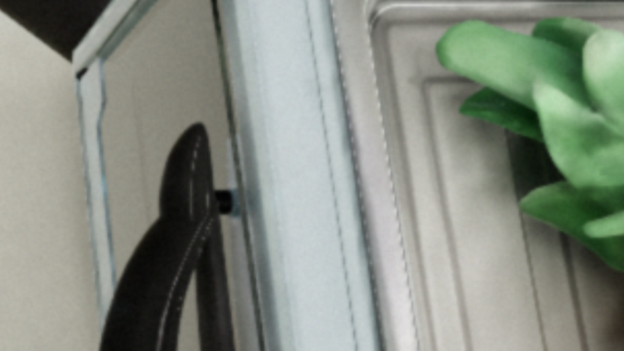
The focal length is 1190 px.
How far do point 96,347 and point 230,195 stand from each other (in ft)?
0.59

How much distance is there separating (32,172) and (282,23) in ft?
0.67

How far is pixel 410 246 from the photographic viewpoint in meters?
0.31

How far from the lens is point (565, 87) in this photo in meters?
0.29

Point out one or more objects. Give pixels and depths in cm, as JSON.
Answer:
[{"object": "light blue appliance", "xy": [224, 73], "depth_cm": 30.4}]

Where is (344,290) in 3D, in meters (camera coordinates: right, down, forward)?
(0.008, 0.027, 0.289)

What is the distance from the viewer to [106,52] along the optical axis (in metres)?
0.42

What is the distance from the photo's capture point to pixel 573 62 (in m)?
0.29

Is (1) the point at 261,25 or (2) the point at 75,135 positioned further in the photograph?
(2) the point at 75,135

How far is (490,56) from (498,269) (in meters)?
0.06

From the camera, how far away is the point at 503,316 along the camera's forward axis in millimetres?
314

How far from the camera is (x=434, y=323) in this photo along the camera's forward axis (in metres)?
0.31

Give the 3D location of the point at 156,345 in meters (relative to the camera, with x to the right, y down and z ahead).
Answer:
(-0.037, 0.040, 0.281)

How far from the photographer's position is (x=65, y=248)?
0.47 m

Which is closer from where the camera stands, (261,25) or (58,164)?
(261,25)

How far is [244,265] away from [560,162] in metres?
0.08

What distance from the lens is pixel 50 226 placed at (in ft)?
1.53
